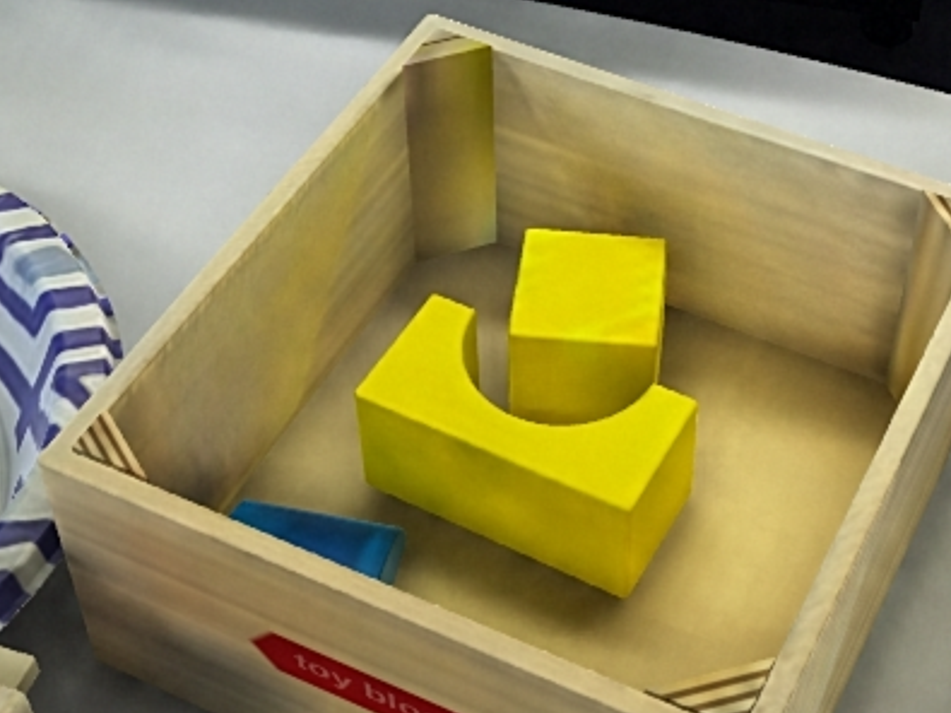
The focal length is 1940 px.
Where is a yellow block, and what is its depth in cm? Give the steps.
Location: (550, 495)
Edge pixels: (370, 371), (681, 509)
Size in the image = sqrt((681 - 370)**2 + (509 - 371)**2) = 340 px
Actual size ~ 6.7 cm
Depth = focal length * actual size / size in the image = 1940 * 6.7 / 340 = 38.2 cm
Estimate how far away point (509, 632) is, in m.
0.371
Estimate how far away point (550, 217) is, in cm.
43.1
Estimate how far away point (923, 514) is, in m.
0.400
